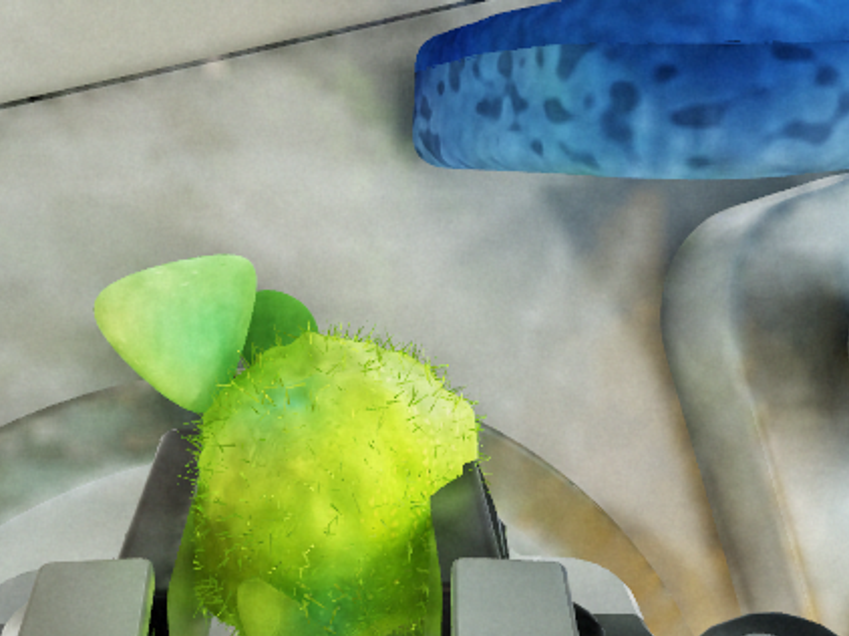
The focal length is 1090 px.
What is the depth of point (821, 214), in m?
0.170
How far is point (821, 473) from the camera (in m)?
0.169
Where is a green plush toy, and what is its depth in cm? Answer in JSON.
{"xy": [351, 463], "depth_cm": 11.1}
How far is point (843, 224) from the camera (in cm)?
17.1
